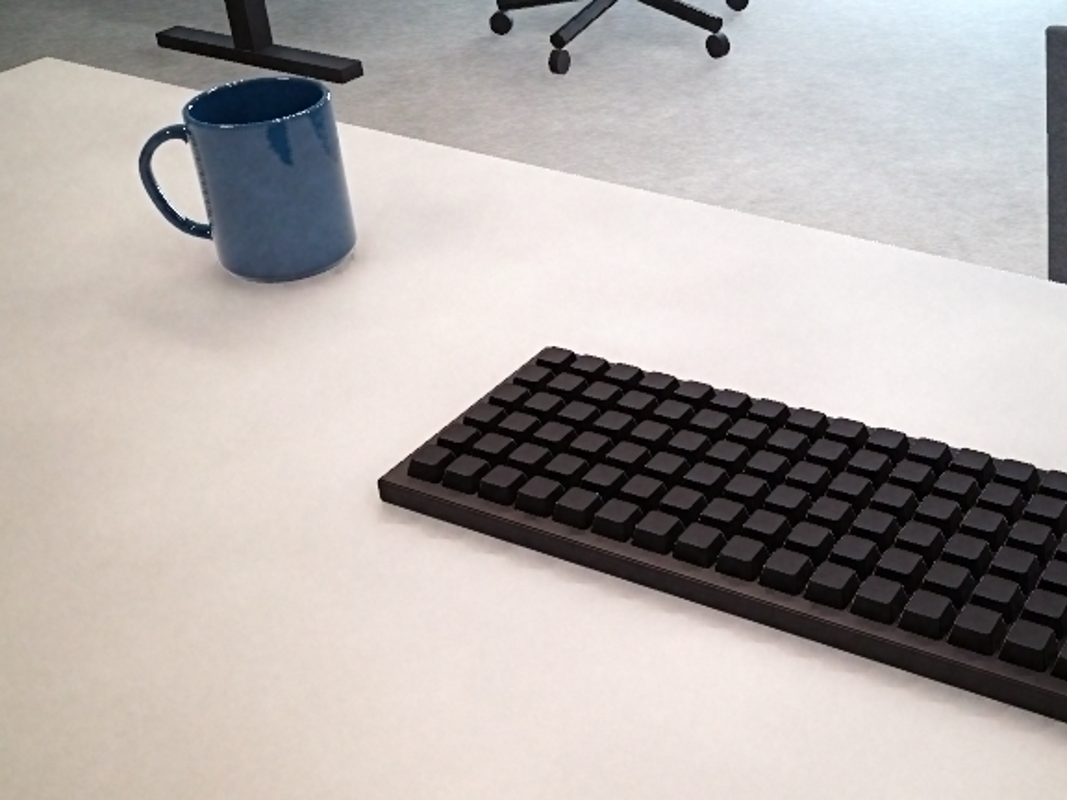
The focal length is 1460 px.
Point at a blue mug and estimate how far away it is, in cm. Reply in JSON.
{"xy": [295, 193], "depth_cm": 79.7}
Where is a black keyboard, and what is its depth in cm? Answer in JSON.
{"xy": [906, 580], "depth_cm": 54.2}
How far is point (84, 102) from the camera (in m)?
1.11
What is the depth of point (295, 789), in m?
0.49
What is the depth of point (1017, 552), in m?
0.55
